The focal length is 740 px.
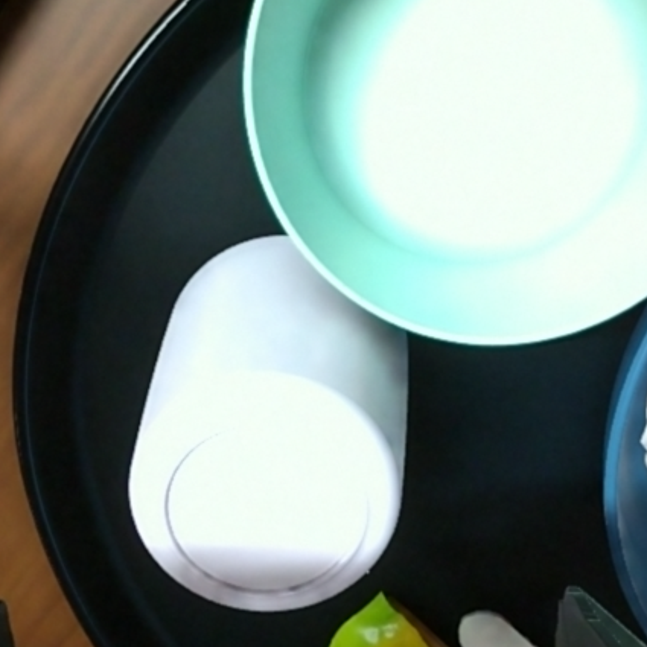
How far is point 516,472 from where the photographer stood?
9.84 inches

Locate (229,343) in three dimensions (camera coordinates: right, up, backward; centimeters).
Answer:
(-2.0, -0.4, -16.2)

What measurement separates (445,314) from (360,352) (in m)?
0.031

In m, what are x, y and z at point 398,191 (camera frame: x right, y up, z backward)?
(0.022, 0.039, -0.215)

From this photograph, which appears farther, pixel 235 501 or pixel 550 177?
pixel 550 177

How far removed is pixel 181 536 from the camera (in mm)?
156

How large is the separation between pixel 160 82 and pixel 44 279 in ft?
0.213

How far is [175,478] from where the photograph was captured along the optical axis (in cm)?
15.1

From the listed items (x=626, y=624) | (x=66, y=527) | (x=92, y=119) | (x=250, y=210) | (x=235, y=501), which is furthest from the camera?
(x=626, y=624)

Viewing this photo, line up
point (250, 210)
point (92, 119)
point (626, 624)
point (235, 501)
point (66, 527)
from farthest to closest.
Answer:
point (626, 624) → point (66, 527) → point (250, 210) → point (92, 119) → point (235, 501)

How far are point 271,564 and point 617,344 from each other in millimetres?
137

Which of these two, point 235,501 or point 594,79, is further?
point 594,79

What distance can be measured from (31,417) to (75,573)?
0.191 feet

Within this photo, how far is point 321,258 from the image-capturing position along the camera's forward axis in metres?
0.178

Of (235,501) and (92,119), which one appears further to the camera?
(92,119)

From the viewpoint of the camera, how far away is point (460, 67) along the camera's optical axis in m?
0.205

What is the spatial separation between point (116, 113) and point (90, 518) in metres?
0.136

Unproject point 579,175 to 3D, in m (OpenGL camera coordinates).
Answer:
(0.074, 0.043, -0.213)

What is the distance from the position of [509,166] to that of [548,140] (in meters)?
0.013

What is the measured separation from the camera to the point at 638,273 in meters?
0.183

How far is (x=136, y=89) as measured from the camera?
19.8 cm

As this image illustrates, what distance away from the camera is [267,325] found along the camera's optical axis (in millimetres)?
167

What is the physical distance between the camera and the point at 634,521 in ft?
0.746
